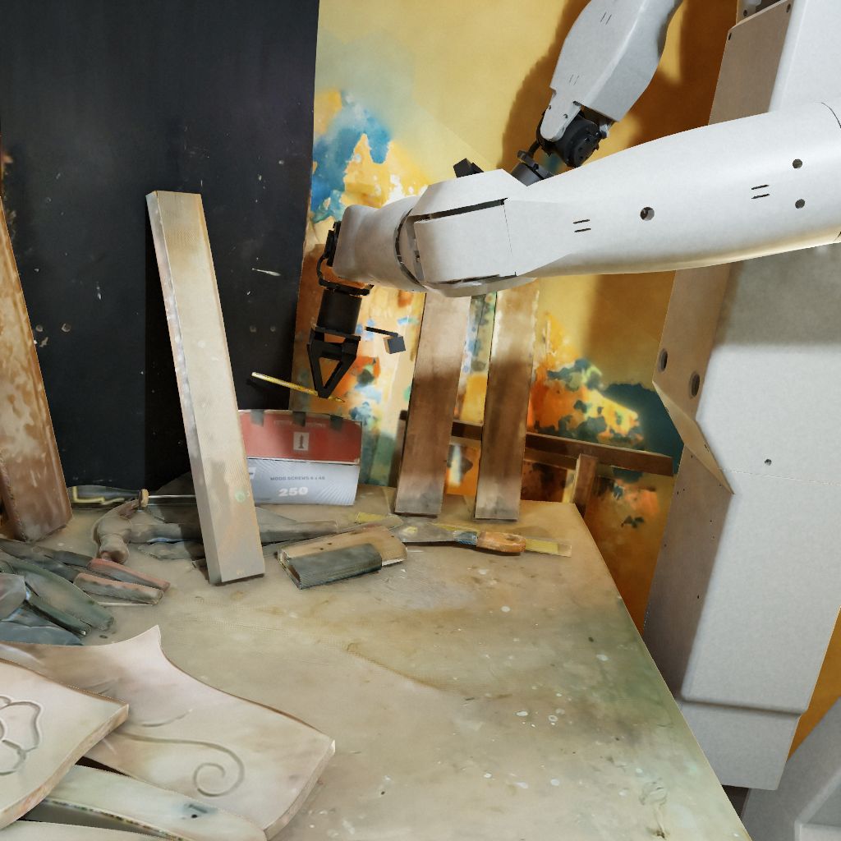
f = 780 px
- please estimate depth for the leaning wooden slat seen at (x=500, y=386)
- Roughly 46.6 inches
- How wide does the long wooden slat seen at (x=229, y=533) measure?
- Roughly 2.7 inches
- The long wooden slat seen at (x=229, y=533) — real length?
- Roughly 19.3 inches
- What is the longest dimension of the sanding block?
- Roughly 6.2 inches
